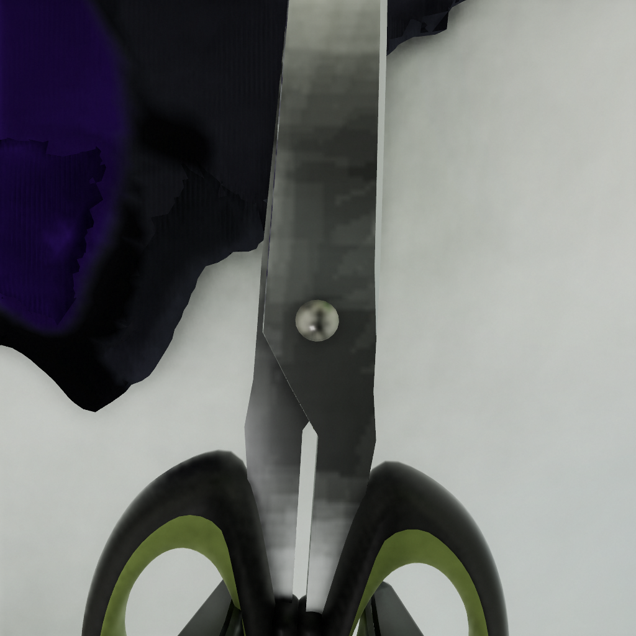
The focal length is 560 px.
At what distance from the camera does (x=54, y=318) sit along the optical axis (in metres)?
0.114

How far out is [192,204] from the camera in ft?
0.309

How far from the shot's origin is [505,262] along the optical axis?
128 millimetres

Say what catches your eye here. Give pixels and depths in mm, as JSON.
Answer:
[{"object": "green handled scissors", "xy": [322, 203], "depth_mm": 64}]

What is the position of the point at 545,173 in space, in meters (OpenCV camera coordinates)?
(0.049, -0.031, 0.120)

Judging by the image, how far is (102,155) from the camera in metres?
0.096

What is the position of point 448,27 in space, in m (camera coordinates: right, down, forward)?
(0.026, -0.057, 0.109)

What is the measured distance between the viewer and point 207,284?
0.131 m

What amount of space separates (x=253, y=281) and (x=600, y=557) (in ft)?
0.431

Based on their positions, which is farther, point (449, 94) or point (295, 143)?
point (449, 94)

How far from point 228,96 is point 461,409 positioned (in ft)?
0.311

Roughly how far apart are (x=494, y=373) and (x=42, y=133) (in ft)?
0.367

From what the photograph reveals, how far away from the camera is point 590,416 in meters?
0.145

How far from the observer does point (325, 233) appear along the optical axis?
0.065 metres

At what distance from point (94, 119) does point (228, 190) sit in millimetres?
27

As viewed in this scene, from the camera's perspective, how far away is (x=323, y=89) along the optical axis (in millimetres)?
61

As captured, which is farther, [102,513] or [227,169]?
[102,513]
